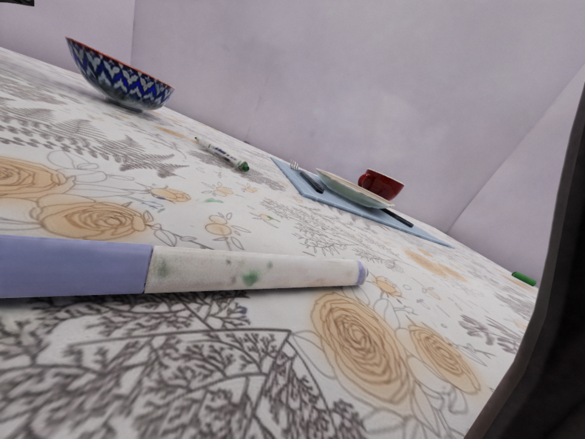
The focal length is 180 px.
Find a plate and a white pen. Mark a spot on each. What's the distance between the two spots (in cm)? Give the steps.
Plate: at (339, 186), depth ≈ 33.9 cm
White pen: at (287, 273), depth ≈ 7.0 cm
Difference in the image plane ≈ 12.1 cm
Depth difference = 33.9 - 7.0 = 26.9 cm
Distance = √(difference in the image plane² + depth difference²) = √(12.1² + 26.9²) = 29.5 cm
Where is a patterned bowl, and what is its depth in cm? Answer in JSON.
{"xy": [123, 86], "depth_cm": 24.6}
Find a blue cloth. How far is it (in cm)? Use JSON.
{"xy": [333, 199], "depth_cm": 29.5}
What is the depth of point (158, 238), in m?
0.071
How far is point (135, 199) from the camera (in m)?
0.087
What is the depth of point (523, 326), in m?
0.146
